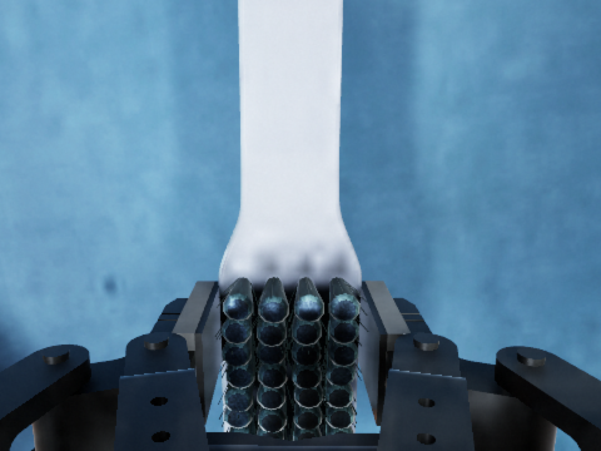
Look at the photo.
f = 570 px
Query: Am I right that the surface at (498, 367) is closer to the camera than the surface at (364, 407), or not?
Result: yes
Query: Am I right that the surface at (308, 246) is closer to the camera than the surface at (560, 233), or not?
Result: yes
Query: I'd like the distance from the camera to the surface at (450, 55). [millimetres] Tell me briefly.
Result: It's roughly 203 millimetres from the lens.
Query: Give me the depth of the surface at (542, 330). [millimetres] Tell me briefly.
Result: About 229 millimetres from the camera.
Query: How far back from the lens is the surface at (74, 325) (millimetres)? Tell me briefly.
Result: Around 225 millimetres.
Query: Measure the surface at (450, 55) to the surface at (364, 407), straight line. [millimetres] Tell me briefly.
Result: They're about 142 millimetres apart.
